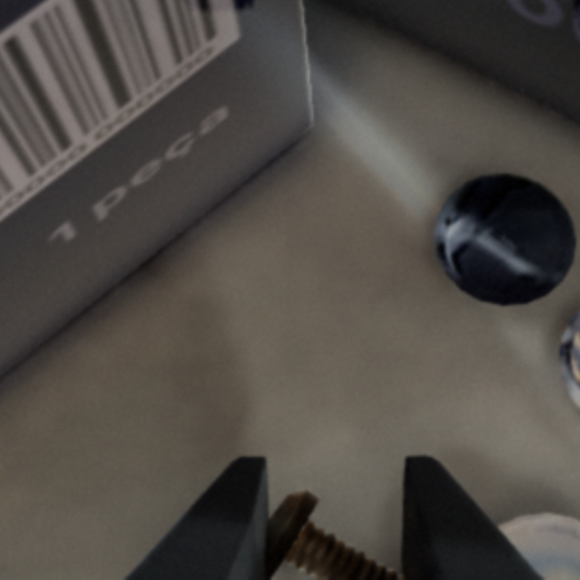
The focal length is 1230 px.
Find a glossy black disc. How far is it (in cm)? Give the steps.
Location: (511, 215)
Edge pixels: (434, 239), (575, 239)
Apparent size = 575 - 434 = 141 px
Physical size ≈ 2.0 cm
Distance = focal length * physical size / apparent size = 1230 * 2.0 / 141 = 17.4 cm
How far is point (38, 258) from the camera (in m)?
0.154
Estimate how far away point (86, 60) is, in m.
0.128
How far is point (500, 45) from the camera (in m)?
0.178
